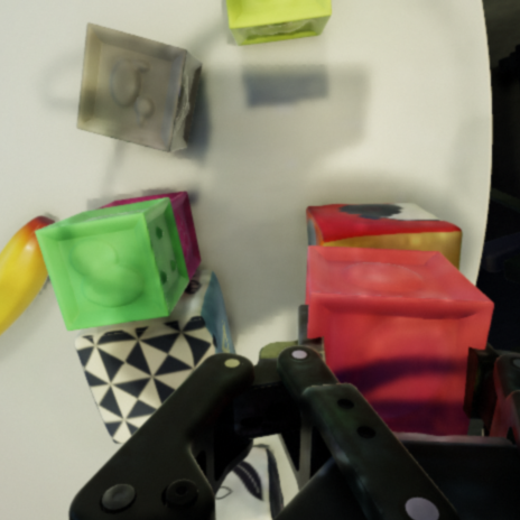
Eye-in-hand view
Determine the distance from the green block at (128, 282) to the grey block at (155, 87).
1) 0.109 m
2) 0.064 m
1
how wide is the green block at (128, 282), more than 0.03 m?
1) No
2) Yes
2
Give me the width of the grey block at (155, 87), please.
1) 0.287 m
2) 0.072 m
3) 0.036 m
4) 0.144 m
2
